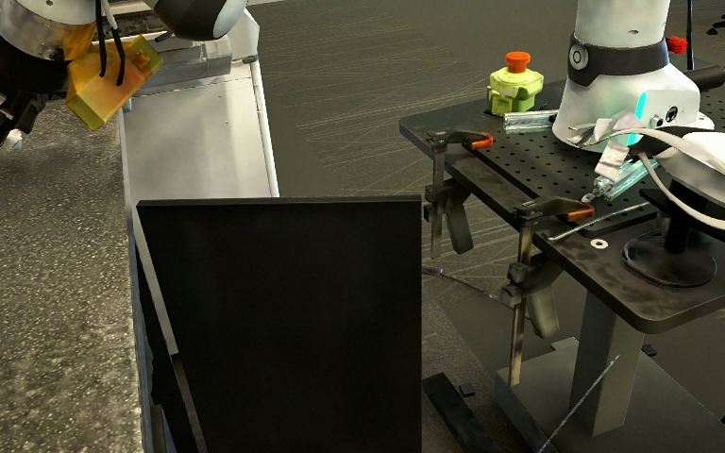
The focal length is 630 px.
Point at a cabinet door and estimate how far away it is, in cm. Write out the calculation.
Pixel: (313, 374)
Endpoints: (169, 323), (421, 323)
Size in pixels = 421 − 169 = 252 px
Real size ≈ 45.5 cm
Depth = focal length × real size / size in pixels = 630 × 45.5 / 252 = 113.8 cm
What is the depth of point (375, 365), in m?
1.176
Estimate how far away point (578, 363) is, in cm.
124.7
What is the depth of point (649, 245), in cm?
71.8
